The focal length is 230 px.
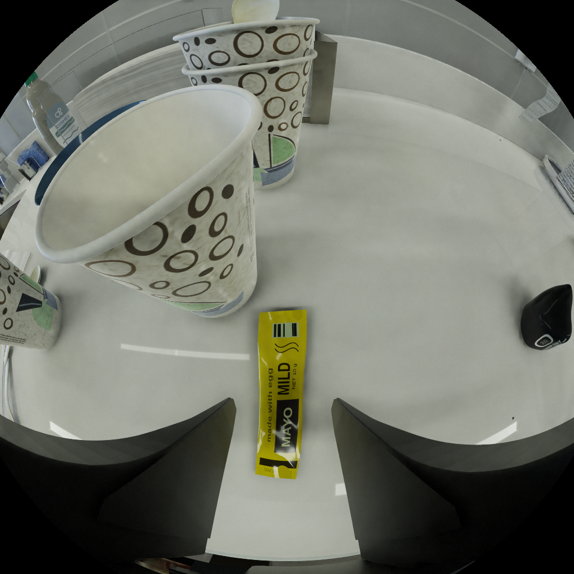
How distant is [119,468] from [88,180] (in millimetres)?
111

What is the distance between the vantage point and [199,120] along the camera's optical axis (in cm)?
8.1

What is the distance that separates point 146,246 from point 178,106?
79 millimetres

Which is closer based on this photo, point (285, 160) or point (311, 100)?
point (285, 160)

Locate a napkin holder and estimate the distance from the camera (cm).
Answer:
(322, 66), 15.8 cm

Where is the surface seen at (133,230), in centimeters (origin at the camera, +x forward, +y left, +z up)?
(3.7, 3.0, 1.1)

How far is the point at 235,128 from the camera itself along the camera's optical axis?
77 millimetres

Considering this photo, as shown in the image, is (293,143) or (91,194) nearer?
(91,194)

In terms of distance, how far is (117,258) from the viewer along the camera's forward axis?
46 millimetres

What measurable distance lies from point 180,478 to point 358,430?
5.8 cm

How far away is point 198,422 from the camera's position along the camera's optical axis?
0.063 metres

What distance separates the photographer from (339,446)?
8.4 cm

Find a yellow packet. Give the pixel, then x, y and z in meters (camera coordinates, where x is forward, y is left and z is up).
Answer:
(288,351), at (0.131, -0.001, -0.038)

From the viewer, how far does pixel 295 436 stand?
115 mm

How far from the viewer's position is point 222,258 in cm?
7.9

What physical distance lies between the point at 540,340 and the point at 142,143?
32.2cm

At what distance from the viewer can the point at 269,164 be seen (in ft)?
0.516

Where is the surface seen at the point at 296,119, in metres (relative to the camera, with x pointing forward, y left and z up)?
(0.129, -0.007, 0.116)

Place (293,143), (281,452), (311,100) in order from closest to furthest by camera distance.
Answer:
1. (281,452)
2. (293,143)
3. (311,100)
